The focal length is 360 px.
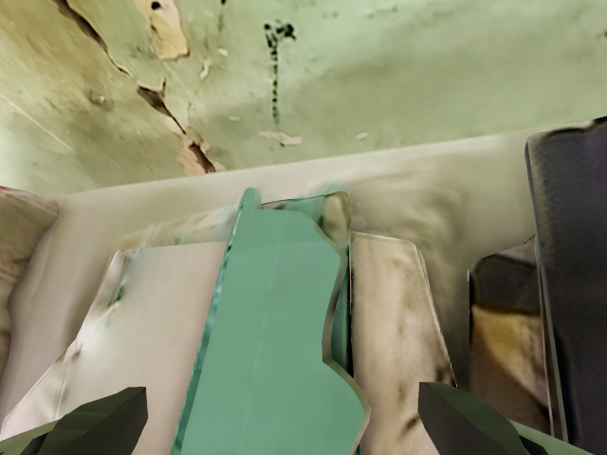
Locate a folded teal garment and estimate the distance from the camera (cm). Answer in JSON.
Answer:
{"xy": [283, 398], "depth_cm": 14.3}

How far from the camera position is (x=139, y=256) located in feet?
0.791

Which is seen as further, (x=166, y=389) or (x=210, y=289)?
(x=210, y=289)

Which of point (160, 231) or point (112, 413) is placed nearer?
point (112, 413)

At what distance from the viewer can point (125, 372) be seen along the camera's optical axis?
0.197 metres

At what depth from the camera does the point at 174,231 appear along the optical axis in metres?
0.281

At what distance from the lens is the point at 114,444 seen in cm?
6.6

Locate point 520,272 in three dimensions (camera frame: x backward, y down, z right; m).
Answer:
(-0.159, 0.019, 0.093)

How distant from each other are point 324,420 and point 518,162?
0.165 meters

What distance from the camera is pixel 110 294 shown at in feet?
0.765

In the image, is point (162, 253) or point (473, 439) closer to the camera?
point (473, 439)

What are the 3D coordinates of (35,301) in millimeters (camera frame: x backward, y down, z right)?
(-304, 63, -228)

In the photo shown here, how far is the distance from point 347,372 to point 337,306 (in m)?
0.028

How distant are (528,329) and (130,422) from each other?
14.5 centimetres

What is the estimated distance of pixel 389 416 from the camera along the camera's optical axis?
0.455 ft

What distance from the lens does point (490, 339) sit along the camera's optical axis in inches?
5.86

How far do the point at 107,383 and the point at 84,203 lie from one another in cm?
22.0

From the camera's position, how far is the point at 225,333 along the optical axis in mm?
174
